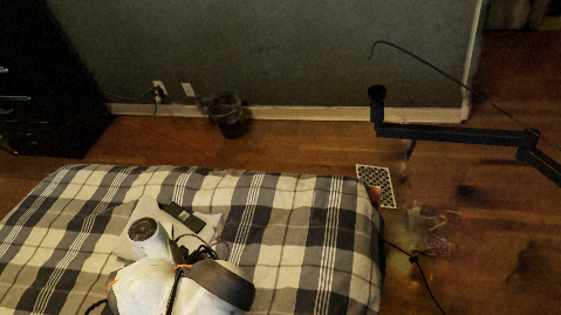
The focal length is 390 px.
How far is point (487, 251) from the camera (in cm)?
182.3
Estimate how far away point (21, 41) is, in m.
2.300
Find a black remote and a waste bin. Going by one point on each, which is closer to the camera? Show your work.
Black remote: pixel (173, 209), depth ~ 145.6 cm
Waste bin: pixel (234, 122), depth ~ 256.9 cm
Comparison: 145.6 < 256.9
Closer: black remote
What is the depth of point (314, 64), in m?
2.378
